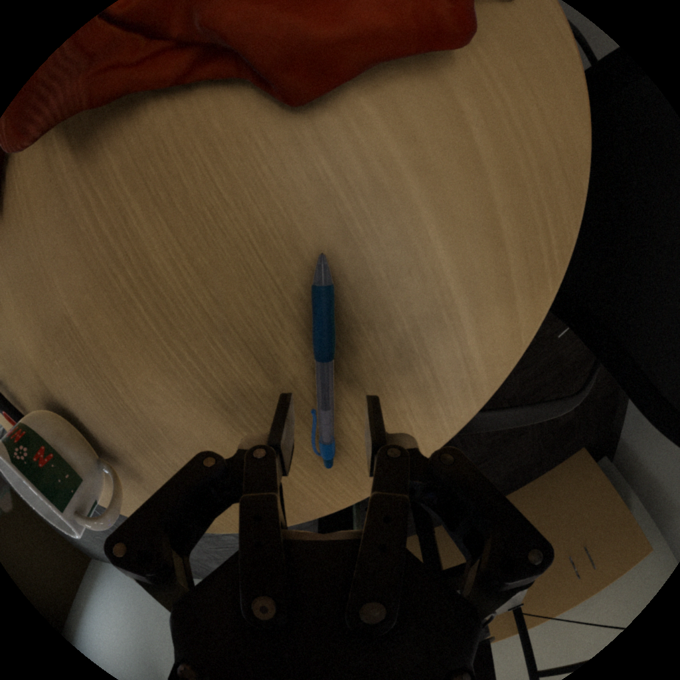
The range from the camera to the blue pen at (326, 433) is 16 centimeters.
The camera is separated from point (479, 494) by 7 centimeters.
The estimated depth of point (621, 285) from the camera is 22 centimeters.
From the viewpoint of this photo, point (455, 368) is 15 centimeters away.
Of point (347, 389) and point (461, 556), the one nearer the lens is point (347, 389).
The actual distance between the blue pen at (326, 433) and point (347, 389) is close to 3 centimeters.
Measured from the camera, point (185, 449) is 18 centimeters away.
